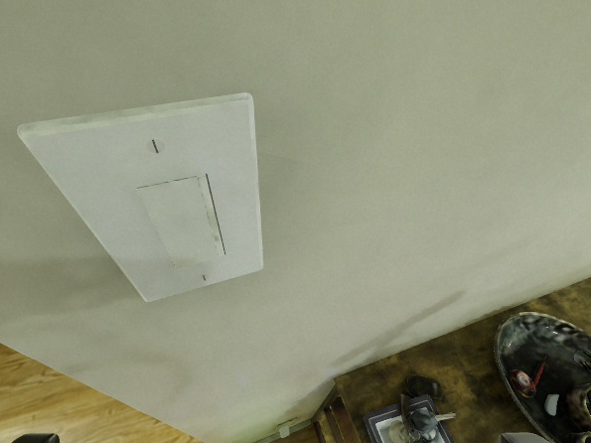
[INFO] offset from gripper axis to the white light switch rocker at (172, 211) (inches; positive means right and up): [-1.9, 1.9]
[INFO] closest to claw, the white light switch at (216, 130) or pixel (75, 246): white light switch at (216, 130)
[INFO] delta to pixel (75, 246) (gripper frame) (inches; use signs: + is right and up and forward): [-3.8, 1.2, 2.5]
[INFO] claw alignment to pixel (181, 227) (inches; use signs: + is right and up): [-1.9, 1.5]
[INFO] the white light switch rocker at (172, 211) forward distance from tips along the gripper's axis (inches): 2.4
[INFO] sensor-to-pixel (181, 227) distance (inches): 5.3
